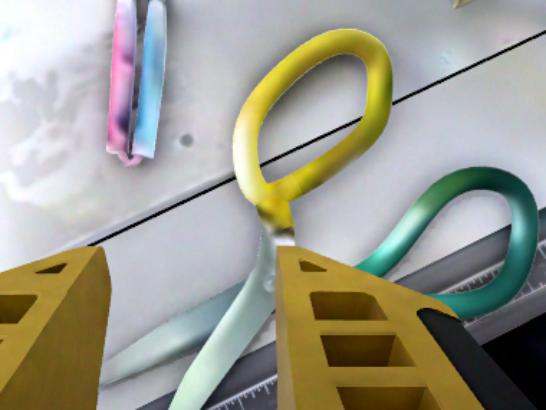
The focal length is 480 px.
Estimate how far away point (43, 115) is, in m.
0.238
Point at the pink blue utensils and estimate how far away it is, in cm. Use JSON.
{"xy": [122, 95], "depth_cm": 22.9}
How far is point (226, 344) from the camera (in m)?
0.212
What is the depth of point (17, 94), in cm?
24.0
